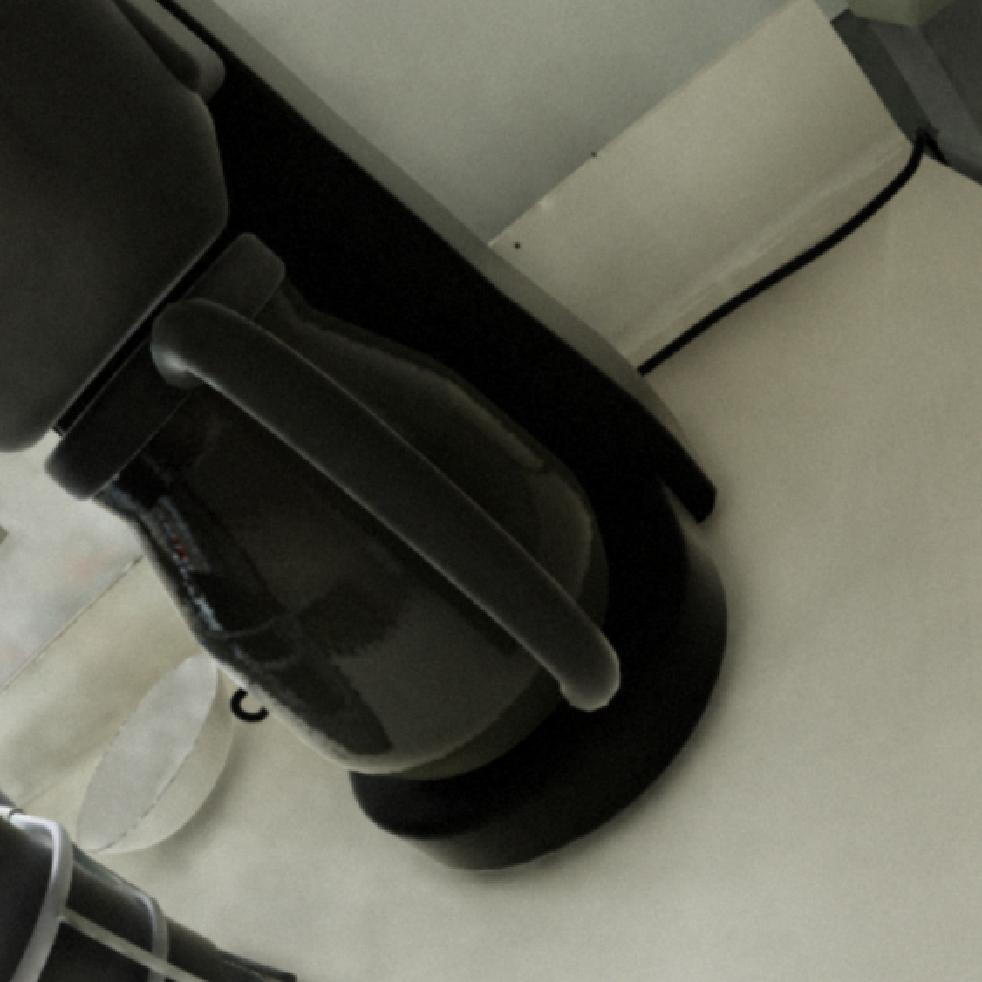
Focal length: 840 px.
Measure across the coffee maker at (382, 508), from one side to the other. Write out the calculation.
Real size ≈ 10.0 cm
Edges: (235, 681), (481, 394)
Size in the image = √((481 - 235)² + (681 - 394)²) = 378 px
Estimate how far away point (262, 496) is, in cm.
19.3
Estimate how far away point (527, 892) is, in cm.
22.9
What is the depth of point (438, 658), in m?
0.20
